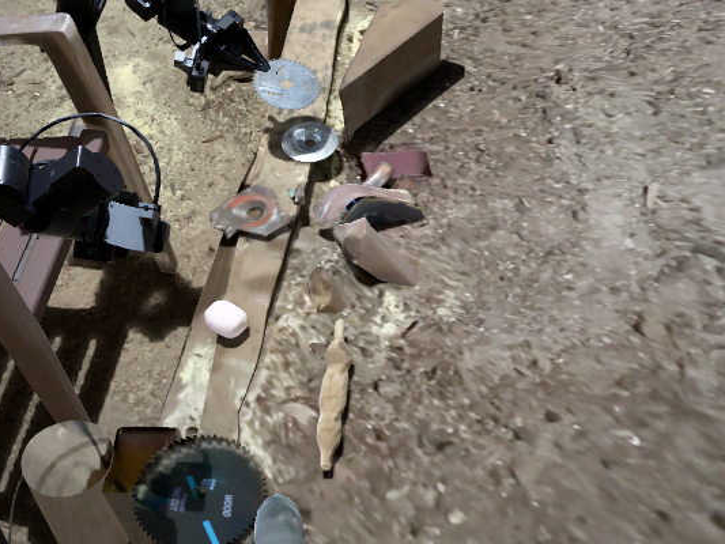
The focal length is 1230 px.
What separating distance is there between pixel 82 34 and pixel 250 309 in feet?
2.38

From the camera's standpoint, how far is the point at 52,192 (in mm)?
1455

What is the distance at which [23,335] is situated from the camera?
189.9 centimetres

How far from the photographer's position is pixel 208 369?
1.95 m

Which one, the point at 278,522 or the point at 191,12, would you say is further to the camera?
the point at 191,12

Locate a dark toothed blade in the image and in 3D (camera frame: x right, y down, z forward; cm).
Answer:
(212, 467), at (-20.1, 26.3, 165.8)

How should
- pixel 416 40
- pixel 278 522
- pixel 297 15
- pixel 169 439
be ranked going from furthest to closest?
pixel 297 15
pixel 416 40
pixel 169 439
pixel 278 522

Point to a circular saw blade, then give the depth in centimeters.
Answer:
[291,97], 200.1 centimeters

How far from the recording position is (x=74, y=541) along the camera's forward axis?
171.6 cm

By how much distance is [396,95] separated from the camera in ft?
7.09

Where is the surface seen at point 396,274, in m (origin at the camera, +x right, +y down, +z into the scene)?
(0.052, 0.003, 1.879)

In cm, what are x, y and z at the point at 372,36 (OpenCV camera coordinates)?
(1.6, -40.3, 210.1)

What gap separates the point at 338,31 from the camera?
2249 mm

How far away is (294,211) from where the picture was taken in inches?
76.98

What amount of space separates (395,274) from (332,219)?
13.5 cm

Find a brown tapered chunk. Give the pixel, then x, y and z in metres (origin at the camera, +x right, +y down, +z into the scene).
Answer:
[367,252], at (0.008, -0.030, 1.868)

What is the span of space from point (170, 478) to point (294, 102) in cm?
66.7

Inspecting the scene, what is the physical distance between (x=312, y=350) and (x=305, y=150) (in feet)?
1.31

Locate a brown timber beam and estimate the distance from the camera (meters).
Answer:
[229,380], 1.752 meters

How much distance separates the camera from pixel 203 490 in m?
1.64

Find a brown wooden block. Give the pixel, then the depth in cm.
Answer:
(388, 37), 209.7 cm

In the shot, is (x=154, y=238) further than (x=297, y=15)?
No
